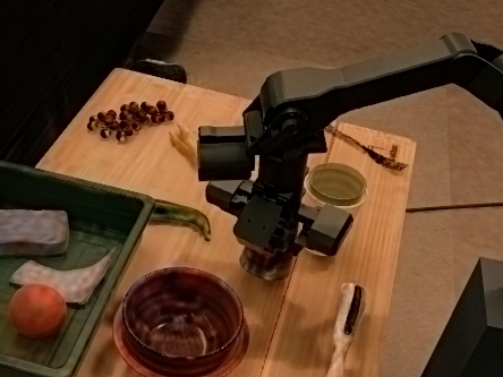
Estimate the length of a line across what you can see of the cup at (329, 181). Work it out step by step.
Physical size ≈ 8.0 cm
Opposite edges: (309, 176), (364, 192)
Apparent size = √((364 - 309)² + (192 - 176)²) = 57 px
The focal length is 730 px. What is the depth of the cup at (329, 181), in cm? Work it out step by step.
Depth = focal length × physical size / apparent size = 730 × 8.0 / 57 = 102.5 cm
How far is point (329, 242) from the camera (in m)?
0.893
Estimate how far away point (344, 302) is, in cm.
98.4
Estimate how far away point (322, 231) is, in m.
0.896
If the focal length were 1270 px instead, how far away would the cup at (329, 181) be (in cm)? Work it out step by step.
Depth = focal length × physical size / apparent size = 1270 × 8.0 / 57 = 178.2 cm
